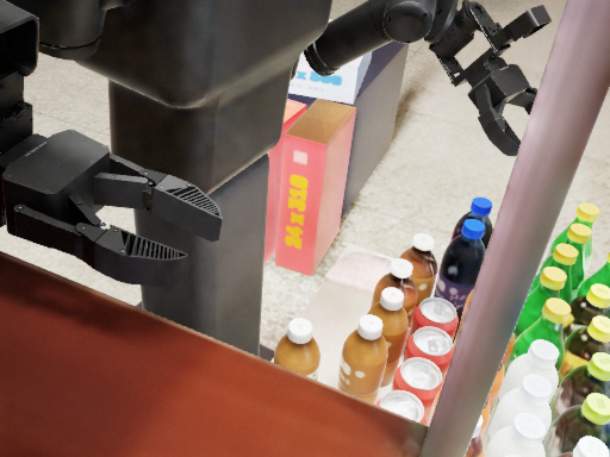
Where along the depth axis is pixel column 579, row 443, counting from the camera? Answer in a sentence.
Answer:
The estimated depth of pixel column 579, row 443 from the camera is 25.6 inches.
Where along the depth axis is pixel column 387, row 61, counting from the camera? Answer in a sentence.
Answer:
The estimated depth of pixel column 387, row 61 from the camera is 87.7 inches.
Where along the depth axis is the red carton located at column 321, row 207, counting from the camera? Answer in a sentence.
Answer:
The estimated depth of the red carton located at column 321, row 207 from the camera is 72.9 inches.
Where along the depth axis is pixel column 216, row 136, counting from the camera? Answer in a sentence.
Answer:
The estimated depth of pixel column 216, row 136 from the camera is 30.2 inches.
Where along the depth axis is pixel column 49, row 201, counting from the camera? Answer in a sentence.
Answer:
The estimated depth of pixel column 49, row 201 from the camera is 18.0 inches.
